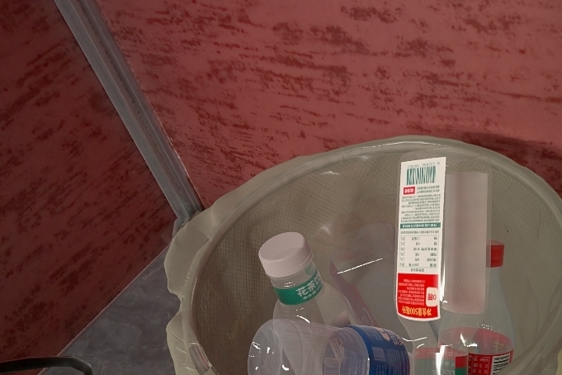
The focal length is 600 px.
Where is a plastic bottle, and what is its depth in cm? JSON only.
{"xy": [448, 239], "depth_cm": 41.2}
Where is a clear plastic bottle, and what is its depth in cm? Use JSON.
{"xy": [337, 368], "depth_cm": 44.3}
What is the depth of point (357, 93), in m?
0.62
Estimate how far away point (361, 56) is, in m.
0.58
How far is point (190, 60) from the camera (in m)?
0.74
